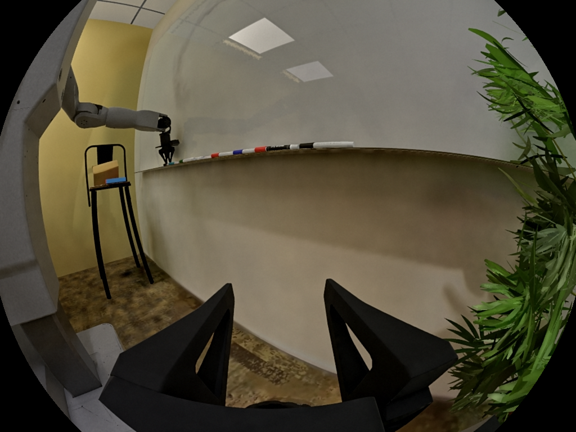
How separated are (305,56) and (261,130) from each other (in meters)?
0.28

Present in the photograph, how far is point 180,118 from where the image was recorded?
903 mm

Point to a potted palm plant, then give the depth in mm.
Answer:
(504,282), 179 mm

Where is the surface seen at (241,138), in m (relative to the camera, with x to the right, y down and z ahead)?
(-0.165, -0.273, 0.674)

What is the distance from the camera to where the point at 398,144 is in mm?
407

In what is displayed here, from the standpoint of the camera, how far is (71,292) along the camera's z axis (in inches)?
33.82

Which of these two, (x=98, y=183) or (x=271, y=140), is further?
(x=98, y=183)

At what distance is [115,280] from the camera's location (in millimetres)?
1181

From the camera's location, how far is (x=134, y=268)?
56.32 inches

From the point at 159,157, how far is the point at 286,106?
3.293ft

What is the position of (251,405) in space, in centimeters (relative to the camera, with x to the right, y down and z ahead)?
(-8.6, 44.8, 33.6)

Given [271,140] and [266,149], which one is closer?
[266,149]

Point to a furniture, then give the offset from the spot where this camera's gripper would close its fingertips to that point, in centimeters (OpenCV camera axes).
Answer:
(106, 150), offset (-142.7, -55.9, 100.9)

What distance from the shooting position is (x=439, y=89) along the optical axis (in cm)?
31.6

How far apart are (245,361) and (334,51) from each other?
3.791 ft

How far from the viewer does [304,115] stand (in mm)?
526

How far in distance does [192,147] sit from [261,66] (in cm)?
50.3

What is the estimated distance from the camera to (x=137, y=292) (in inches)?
43.17
